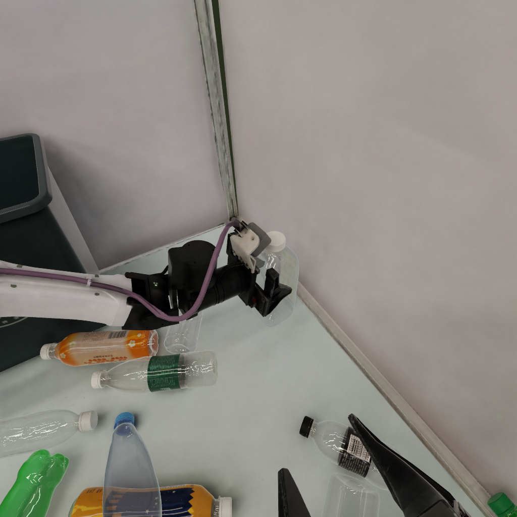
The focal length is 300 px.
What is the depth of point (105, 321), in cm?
41.8
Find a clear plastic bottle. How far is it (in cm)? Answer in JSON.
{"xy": [121, 378], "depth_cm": 53.3}
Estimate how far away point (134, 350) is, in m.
0.572
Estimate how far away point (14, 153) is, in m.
0.578
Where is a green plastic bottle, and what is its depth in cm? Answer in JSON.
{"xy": [28, 502], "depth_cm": 41.6}
